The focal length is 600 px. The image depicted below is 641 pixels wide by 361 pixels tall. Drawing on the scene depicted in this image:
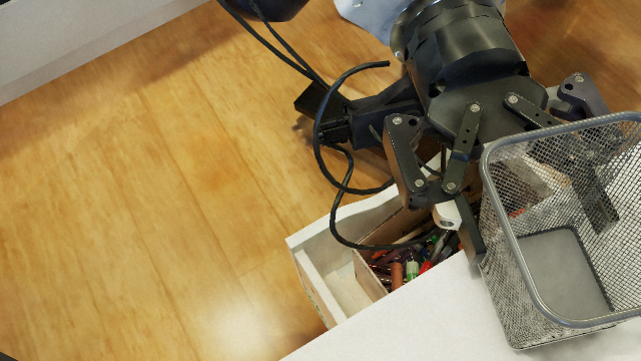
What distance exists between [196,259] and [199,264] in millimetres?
14

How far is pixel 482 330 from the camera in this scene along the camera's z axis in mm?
373

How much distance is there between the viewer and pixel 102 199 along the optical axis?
1351 millimetres

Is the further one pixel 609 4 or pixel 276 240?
pixel 609 4

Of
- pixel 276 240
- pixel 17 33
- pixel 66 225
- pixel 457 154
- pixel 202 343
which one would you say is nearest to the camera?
pixel 457 154

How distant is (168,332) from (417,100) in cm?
86.6

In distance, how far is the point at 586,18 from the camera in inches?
57.11

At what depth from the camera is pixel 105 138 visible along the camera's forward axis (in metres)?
1.440

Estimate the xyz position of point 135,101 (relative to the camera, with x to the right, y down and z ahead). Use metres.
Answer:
(-0.462, -0.197, 1.490)

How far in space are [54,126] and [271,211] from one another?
2.044 ft

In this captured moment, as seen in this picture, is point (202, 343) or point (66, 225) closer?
point (202, 343)

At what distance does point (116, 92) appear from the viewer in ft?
4.965

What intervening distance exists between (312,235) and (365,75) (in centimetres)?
80.9

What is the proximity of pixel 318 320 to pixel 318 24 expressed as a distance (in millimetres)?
786

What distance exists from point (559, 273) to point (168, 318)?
953mm

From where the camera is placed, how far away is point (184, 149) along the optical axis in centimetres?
139.4

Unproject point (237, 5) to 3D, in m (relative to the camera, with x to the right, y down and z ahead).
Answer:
(-0.061, -0.129, 0.439)

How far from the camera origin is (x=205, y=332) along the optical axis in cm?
116.0

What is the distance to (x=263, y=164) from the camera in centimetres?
134.5

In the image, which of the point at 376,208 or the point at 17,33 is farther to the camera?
the point at 17,33

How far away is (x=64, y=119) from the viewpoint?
1.488 metres

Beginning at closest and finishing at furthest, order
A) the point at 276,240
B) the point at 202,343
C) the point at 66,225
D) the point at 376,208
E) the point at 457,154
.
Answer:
1. the point at 457,154
2. the point at 376,208
3. the point at 202,343
4. the point at 276,240
5. the point at 66,225

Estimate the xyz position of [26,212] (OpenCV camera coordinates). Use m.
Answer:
(-0.670, 0.072, 1.358)
